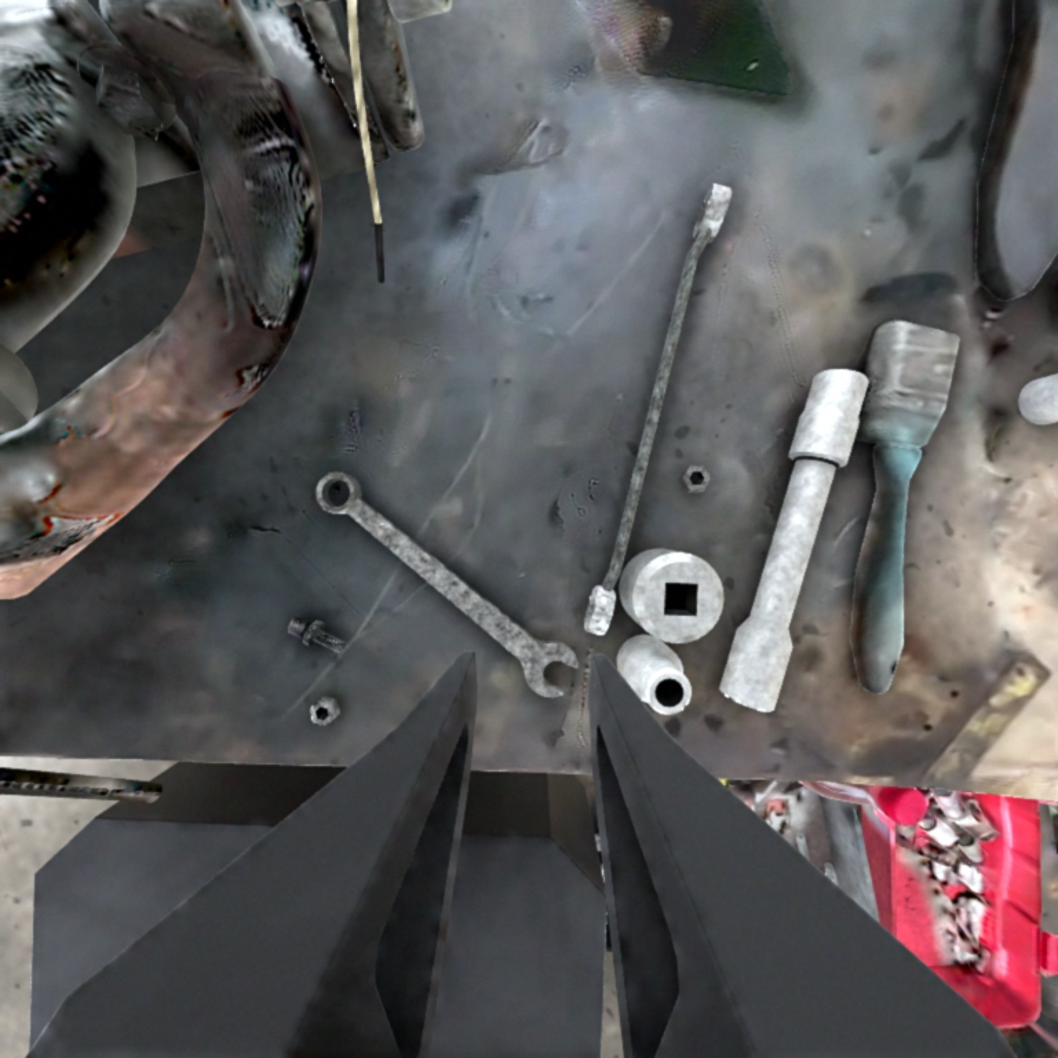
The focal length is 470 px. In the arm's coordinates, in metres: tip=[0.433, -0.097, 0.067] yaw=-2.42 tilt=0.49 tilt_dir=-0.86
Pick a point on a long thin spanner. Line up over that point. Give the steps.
Long thin spanner: pixel (704, 225)
Where the gripper would land: (532, 599)
Offset right in the picture ≈ 0.070 m
Offset up in the picture ≈ 0.165 m
Picture right, in the arm's axes = (cos(yaw), sin(yaw)) = (cos(-2.42), sin(-2.42)) = (-0.751, -0.661)
Picture up, in the arm's axes = (-sin(yaw), cos(yaw)) = (0.661, -0.751)
Move = offset right × picture right + offset up × picture up = 0.070 × (-0.751, -0.661) + 0.165 × (0.661, -0.751) = (0.056, -0.170) m
New position = tip + move = (0.433, -0.097) + (0.056, -0.170) = (0.489, -0.267) m
Length of the move = √(0.056² + (-0.170)²) = 0.179 m
Lined up to begin with (within 0.02 m)? 0.179 ≥ 0.02, so no
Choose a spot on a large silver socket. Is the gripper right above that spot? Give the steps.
Large silver socket: pixel (695, 595)
Where the gripper would land: (532, 599)
Offset right in the picture ≈ 0.065 m
Offset up in the picture ≈ 0.008 m
Picture right, in the arm's axes = (cos(yaw), sin(yaw)) = (cos(-2.42), sin(-2.42)) = (-0.751, -0.661)
Picture up, in the arm's axes = (-sin(yaw), cos(yaw)) = (0.661, -0.751)
Move = offset right × picture right + offset up × picture up = 0.065 × (-0.751, -0.661) + 0.008 × (0.661, -0.751) = (-0.044, -0.049) m
New position = tip + move = (0.433, -0.097) + (-0.044, -0.049) = (0.389, -0.146) m
Length of the move = √((-0.044)² + (-0.049)²) = 0.066 m
Lined up (within 0.02 m)? 0.066 ≥ 0.02, so no
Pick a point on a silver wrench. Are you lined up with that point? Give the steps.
Silver wrench: pixel (484, 616)
Where the gripper would land: (532, 599)
Offset right in the picture ≈ -0.022 m
Offset up in the picture ≈ -0.007 m
Picture right, in the arm's axes = (cos(yaw), sin(yaw)) = (cos(-2.42), sin(-2.42)) = (-0.751, -0.661)
Picture up, in the arm's axes = (-sin(yaw), cos(yaw)) = (0.661, -0.751)
Move = offset right × picture right + offset up × picture up = -0.022 × (-0.751, -0.661) + (-0.007) × (0.661, -0.751) = (0.012, 0.020) m
New position = tip + move = (0.433, -0.097) + (0.012, 0.020) = (0.445, -0.077) m
Length of the move = √(0.012² + 0.020²) = 0.023 m
Lined up (within 0.02 m)? 0.023 ≥ 0.02, so no
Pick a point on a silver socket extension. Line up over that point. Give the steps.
Silver socket extension: pixel (741, 675)
Where the gripper would land: (532, 599)
Offset right in the picture ≈ 0.089 m
Offset up in the picture ≈ -0.028 m
Picture right, in the arm's axes = (cos(yaw), sin(yaw)) = (cos(-2.42), sin(-2.42)) = (-0.751, -0.661)
Picture up, in the arm's axes = (-sin(yaw), cos(yaw)) = (0.661, -0.751)
Move = offset right × picture right + offset up × picture up = 0.089 × (-0.751, -0.661) + (-0.028) × (0.661, -0.751) = (-0.085, -0.038) m
New position = tip + move = (0.433, -0.097) + (-0.085, -0.038) = (0.348, -0.135) m
Length of the move = √((-0.085)² + (-0.038)²) = 0.093 m
Lined up to begin with (within 0.02 m)? 0.093 ≥ 0.02, so no
